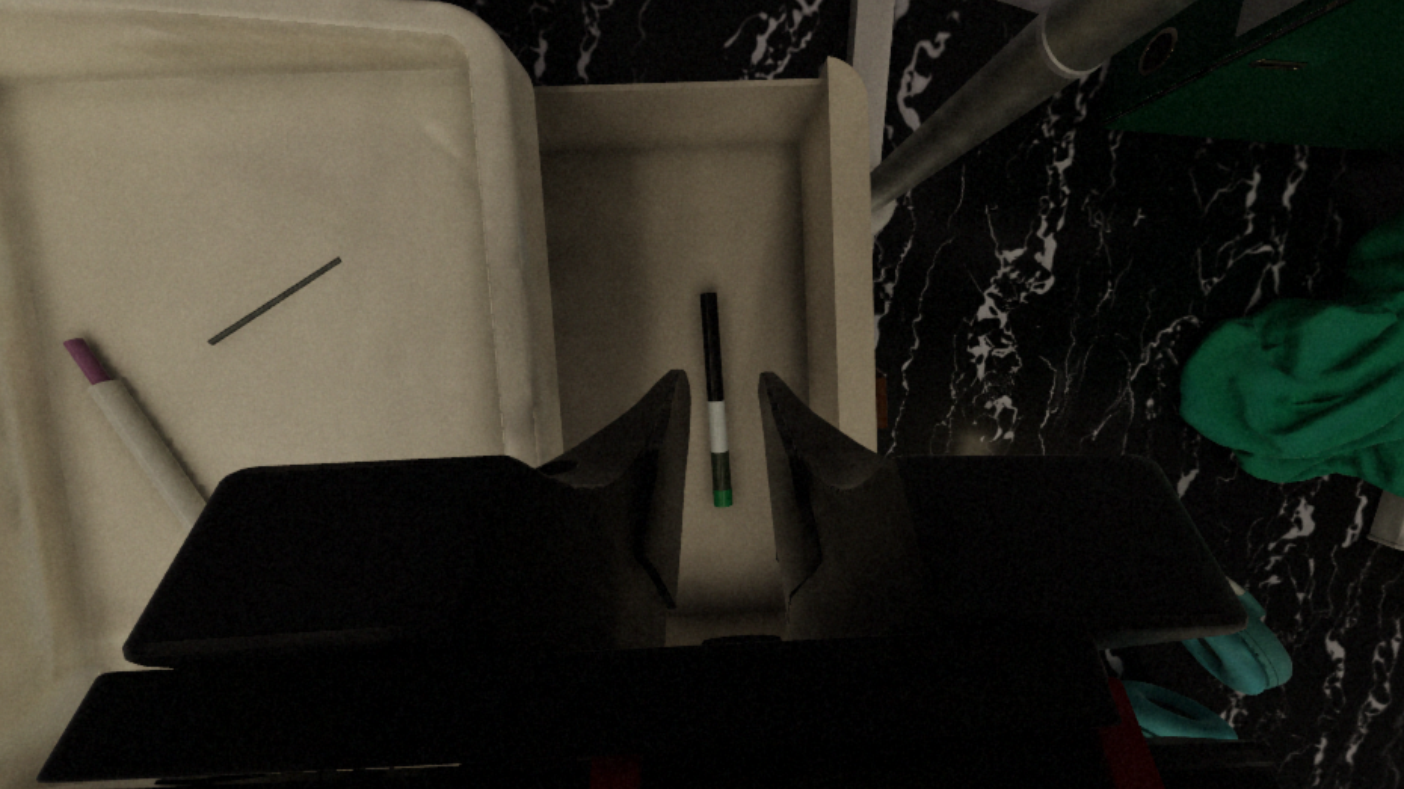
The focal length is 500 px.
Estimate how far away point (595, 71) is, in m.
0.40
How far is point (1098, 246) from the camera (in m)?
0.43
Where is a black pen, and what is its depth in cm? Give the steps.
Location: (720, 442)
Edge pixels: (706, 292), (723, 506)
Span in the image = sqrt((723 - 706)^2 + (506 - 292)^2) = 215 px
Physical span: about 11.3 cm
Depth = focal length * physical span / span in the image = 500 * 11.3 / 215 = 26.3 cm
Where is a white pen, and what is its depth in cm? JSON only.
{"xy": [175, 497], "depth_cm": 17.7}
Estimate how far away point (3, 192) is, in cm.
17.1
